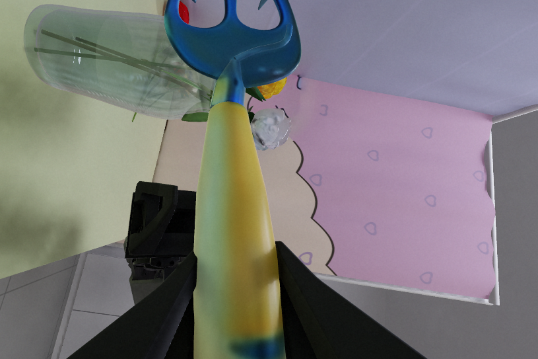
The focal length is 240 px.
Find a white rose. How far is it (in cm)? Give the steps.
Pixel: (274, 133)
Edge pixels: (268, 108), (275, 147)
Apparent size = sqrt((275 - 268)^2 + (147 - 108)^2) = 40 px
Actual size: about 4.0 cm
Depth = focal length * actual size / apparent size = 240 * 4.0 / 40 = 24.0 cm
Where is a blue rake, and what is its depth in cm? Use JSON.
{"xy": [243, 315], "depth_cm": 8.0}
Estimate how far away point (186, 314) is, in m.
0.09
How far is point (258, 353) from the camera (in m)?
0.08
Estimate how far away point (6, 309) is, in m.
1.23
